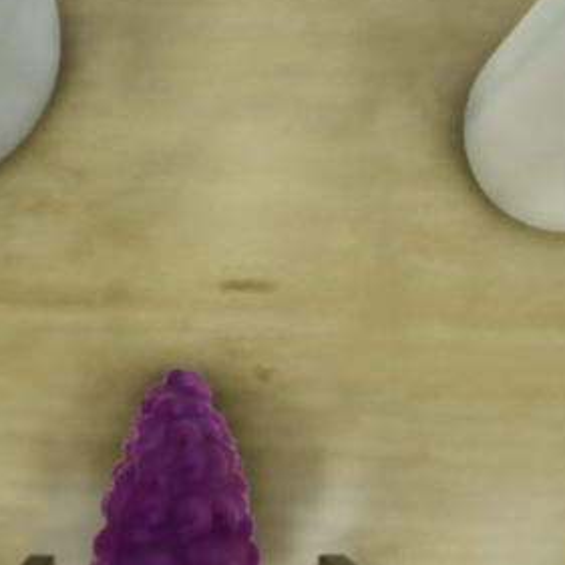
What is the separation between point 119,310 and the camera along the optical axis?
0.395 ft

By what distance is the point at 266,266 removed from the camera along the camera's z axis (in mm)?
138

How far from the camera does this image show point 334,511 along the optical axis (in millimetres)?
119

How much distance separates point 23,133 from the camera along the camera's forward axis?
12.6cm

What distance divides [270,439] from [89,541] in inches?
2.82

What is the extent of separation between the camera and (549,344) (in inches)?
6.12

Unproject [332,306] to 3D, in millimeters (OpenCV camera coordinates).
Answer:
(13, 12, 140)

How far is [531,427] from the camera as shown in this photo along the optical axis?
0.145 metres

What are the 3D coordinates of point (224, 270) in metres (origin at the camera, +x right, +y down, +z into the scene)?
(-0.023, -0.001, 0.134)

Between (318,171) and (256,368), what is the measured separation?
7.0cm

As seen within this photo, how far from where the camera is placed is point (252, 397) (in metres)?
0.123

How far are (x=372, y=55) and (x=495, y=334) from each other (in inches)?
4.03

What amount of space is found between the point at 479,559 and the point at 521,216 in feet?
0.375

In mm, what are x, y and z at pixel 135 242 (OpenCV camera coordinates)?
(-52, -11, 129)

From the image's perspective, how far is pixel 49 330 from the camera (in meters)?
0.112

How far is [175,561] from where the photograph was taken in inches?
2.63
